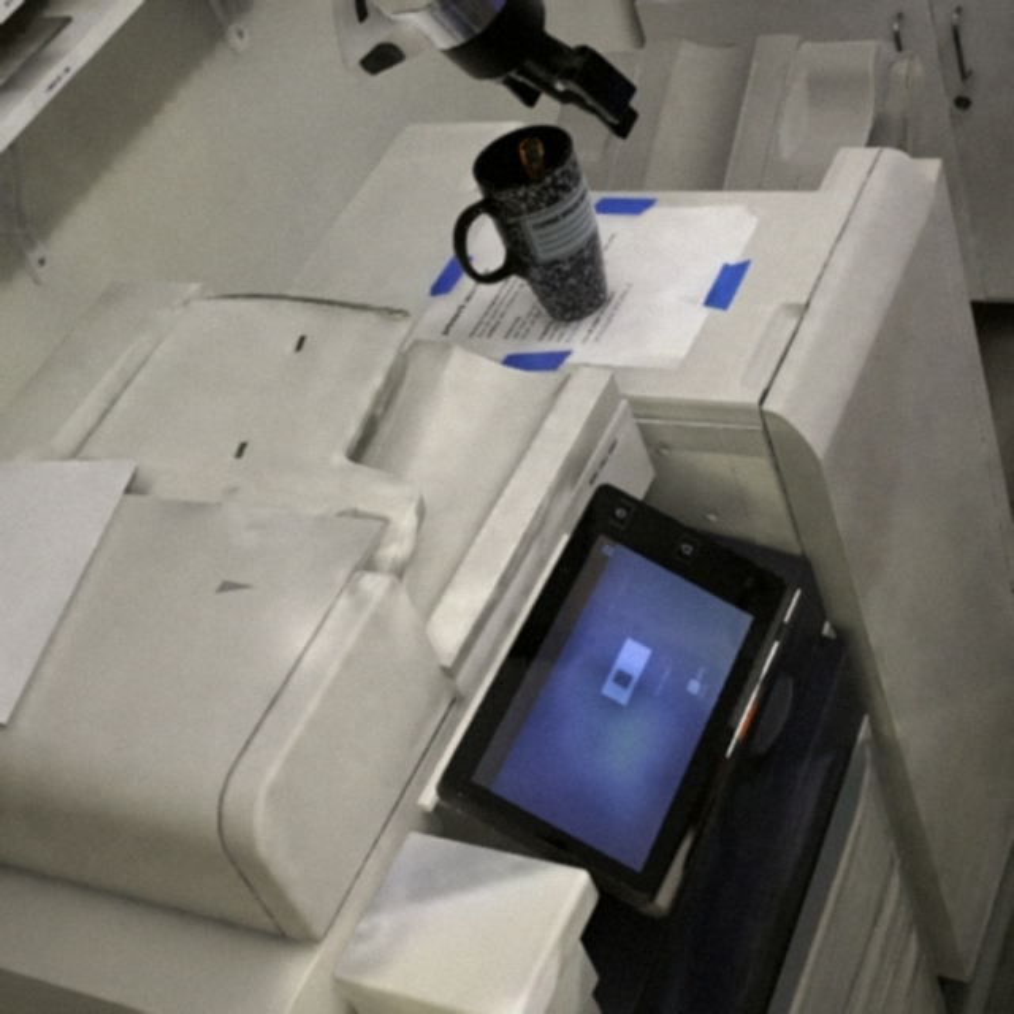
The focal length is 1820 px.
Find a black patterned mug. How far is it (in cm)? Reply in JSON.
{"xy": [572, 290], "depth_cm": 156.1}
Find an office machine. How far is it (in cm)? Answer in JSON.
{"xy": [167, 683], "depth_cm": 119.5}
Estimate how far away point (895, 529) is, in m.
1.637
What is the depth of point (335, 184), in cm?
214.8
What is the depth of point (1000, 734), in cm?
200.8
